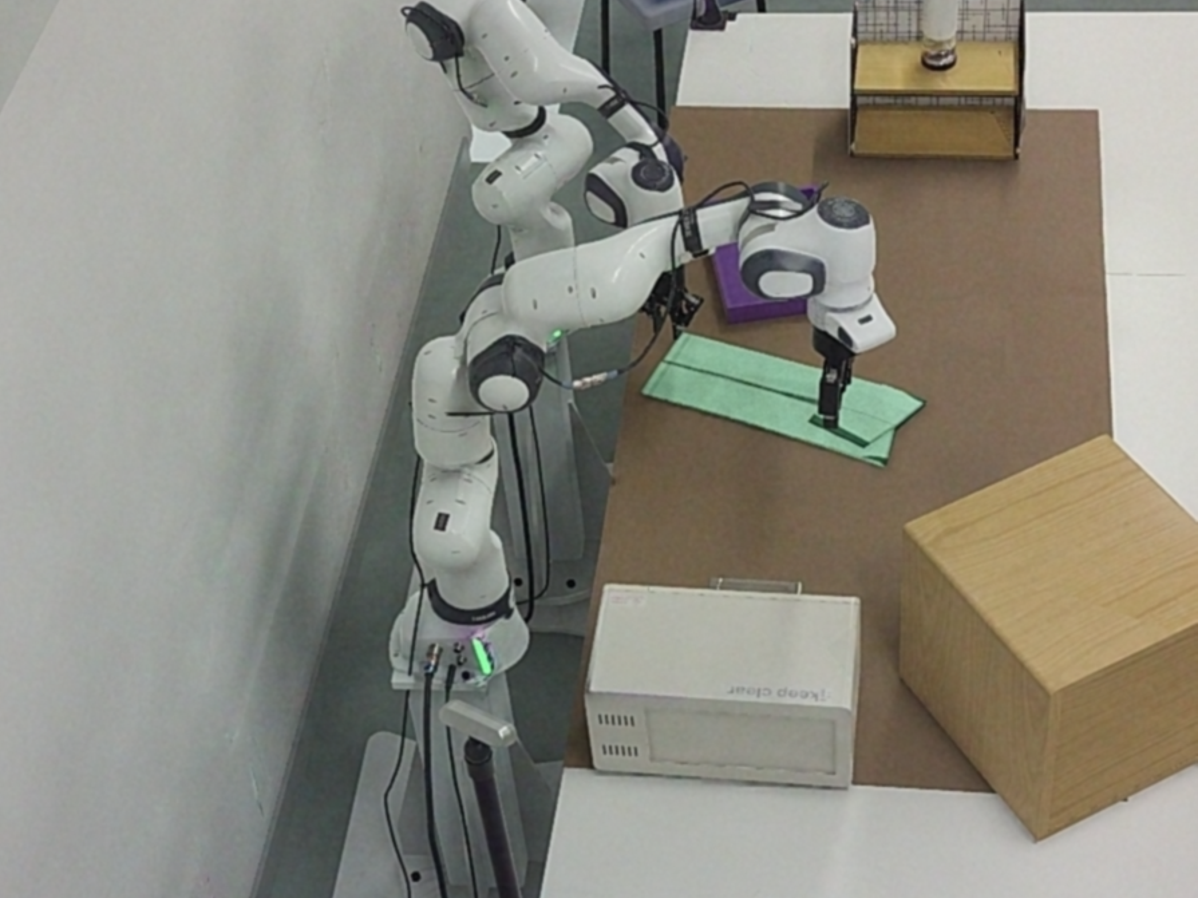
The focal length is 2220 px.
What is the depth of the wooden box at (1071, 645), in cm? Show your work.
Physical span ≈ 47.0 cm
Edge pixels: (991, 485), (1144, 789)
Span in pixels = √((1144 - 991)² + (789 - 485)²) = 340 px
Distance from the camera = focal length × physical span / span in pixels = 2220 × 47.0 / 340 = 306.9 cm
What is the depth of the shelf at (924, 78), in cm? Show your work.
Physical span ≈ 32.8 cm
Edge pixels: (849, 78), (1025, 78)
Span in pixels = 1025 - 849 = 176 px
Distance from the camera = focal length × physical span / span in pixels = 2220 × 32.8 / 176 = 413.7 cm
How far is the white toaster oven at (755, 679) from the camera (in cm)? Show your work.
Physical span ≈ 37.0 cm
Edge pixels: (589, 668), (857, 687)
Span in pixels = √((857 - 589)² + (687 - 668)²) = 269 px
Distance from the camera = focal length × physical span / span in pixels = 2220 × 37.0 / 269 = 305.4 cm
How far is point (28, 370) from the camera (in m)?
2.896
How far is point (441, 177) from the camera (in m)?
5.230
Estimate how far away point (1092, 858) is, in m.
3.009
